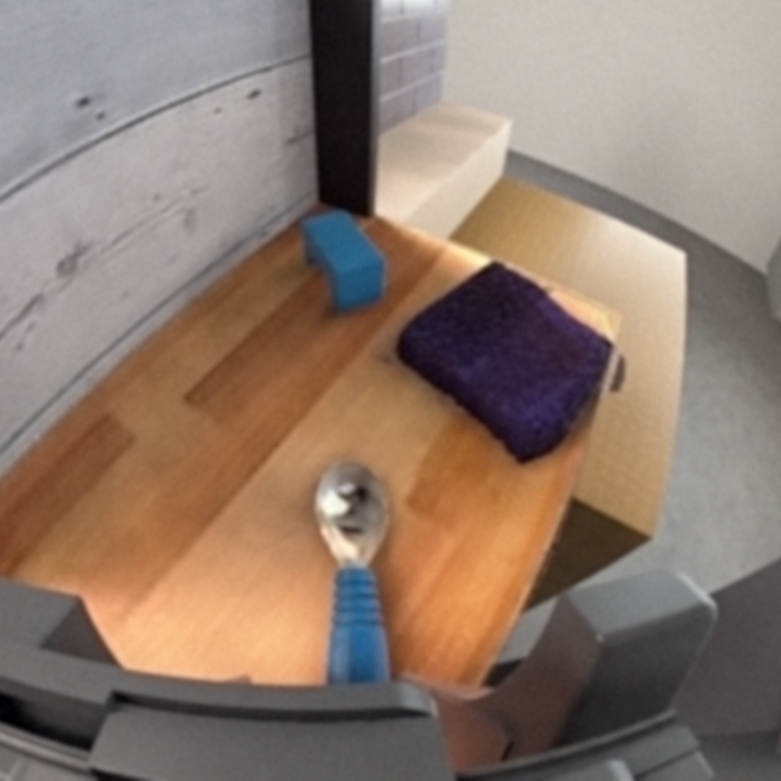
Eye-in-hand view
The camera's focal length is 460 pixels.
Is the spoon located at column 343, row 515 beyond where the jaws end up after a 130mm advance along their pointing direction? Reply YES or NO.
NO
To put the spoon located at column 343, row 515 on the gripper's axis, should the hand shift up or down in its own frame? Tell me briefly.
The gripper should go up.
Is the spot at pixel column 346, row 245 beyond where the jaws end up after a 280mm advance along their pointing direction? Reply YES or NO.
NO
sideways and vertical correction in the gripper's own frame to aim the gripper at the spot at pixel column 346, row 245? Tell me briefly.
Move 12mm right and 151mm up.
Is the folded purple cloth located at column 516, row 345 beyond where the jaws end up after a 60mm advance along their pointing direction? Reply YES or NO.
YES
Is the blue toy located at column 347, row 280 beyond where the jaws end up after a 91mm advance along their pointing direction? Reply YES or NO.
YES
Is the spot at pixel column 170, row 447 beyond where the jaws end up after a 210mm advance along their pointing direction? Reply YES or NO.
NO
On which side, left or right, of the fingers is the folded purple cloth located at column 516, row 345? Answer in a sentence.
From the hand's current position, the folded purple cloth located at column 516, row 345 is to the right.
